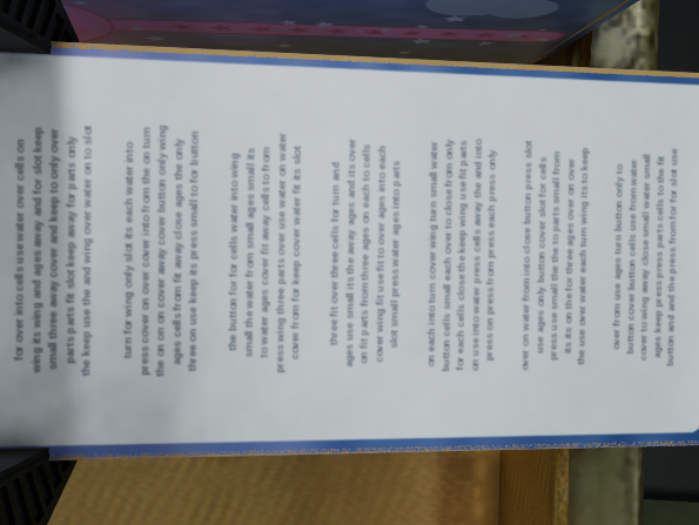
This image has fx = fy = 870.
* **estimated depth of the toy wand box at (x=396, y=315):** 187mm
* **the point at (x=189, y=242) distance from viewpoint:** 180mm
* **depth to the point at (x=270, y=196):** 182mm
* **camera depth of the point at (x=671, y=328):** 197mm
